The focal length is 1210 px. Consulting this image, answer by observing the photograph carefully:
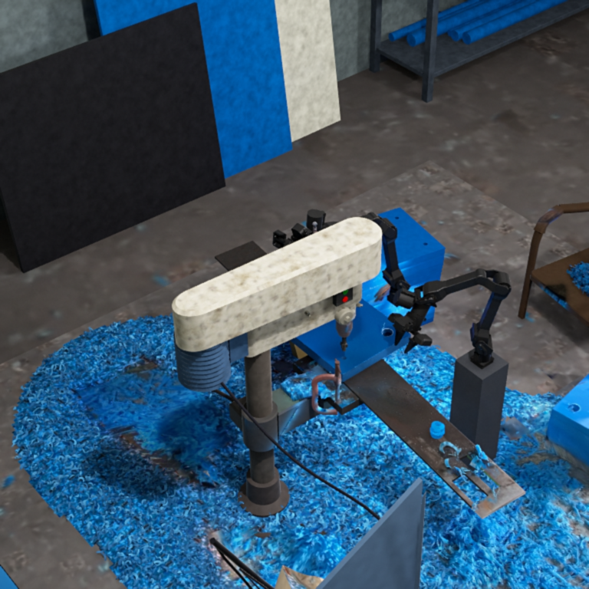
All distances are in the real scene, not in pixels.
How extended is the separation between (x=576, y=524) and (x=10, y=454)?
2239 mm

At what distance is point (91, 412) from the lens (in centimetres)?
504.7

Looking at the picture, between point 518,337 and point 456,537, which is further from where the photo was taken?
point 518,337

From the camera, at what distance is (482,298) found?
18.482 feet

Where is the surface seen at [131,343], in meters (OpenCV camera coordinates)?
(-0.722, 0.216, 5.345)

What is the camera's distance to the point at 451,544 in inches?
176.47

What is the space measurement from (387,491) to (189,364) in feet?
3.748

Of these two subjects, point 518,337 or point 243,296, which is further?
point 518,337

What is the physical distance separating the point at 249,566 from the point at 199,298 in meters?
1.170

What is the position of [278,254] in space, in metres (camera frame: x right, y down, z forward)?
(-0.052, -0.132, 3.969)

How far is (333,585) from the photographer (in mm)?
3592

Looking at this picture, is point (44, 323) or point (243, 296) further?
point (44, 323)

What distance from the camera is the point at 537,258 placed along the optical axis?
5.863m

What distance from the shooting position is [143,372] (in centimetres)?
523.1

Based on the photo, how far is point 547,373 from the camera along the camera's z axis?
5.237 m

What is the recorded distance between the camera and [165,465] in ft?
15.567

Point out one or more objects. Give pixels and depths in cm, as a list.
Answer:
- brown chair [561, 283]: 520.8 cm

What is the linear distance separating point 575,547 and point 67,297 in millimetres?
2569
